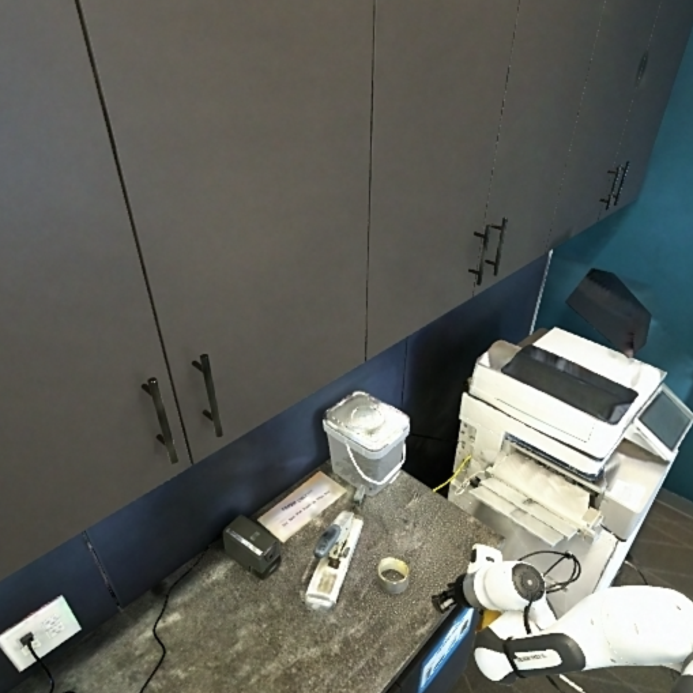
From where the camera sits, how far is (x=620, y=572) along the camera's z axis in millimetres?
2309

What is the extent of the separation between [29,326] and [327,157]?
48.2cm

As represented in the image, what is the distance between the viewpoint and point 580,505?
63.33 inches

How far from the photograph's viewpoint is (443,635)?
143.6cm

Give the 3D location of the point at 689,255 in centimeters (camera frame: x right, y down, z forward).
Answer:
(146.9, -38.9, 211.0)

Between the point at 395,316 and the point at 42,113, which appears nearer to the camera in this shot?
the point at 42,113

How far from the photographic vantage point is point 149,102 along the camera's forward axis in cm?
60.4

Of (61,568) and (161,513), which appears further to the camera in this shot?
(161,513)

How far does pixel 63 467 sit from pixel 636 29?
1.803 m

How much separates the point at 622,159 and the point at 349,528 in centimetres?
160.7

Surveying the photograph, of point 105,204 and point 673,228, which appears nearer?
point 105,204

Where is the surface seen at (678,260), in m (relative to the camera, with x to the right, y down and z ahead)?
(1.446, -0.372, 2.146)

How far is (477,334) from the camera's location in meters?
2.272

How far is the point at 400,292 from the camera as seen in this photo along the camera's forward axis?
1.118m

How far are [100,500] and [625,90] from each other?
1.813 m

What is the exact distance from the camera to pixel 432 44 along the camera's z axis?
89.3 cm

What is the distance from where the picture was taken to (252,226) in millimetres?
770
